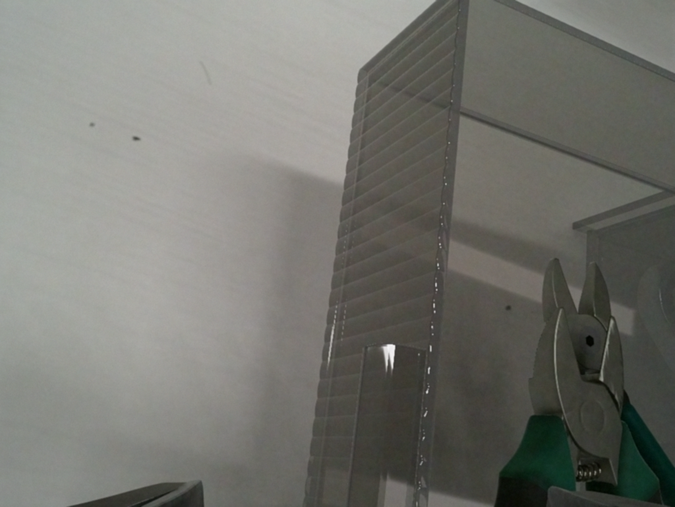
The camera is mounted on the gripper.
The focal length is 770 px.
Let me know how far beyond the green handled cutting pliers @ <565, 394> point <149, 401> sits along the viewing direction.

36 mm

As seen in the photo, which lies farther from the camera: point <552, 445> or point <186, 368>?

Point <186, 368>

How much distance lies between the green handled cutting pliers @ <565, 394> and point <149, 401>, point to point?

120 mm

Let me know whether point <304, 482> is farther from the camera than 200 mm. Answer yes or no.

Yes

What depth does the camera see point <146, 121> at?

248 mm

Check whether the distance from the camera to point <226, 440> is below 330 mm. Answer yes or no.

Yes

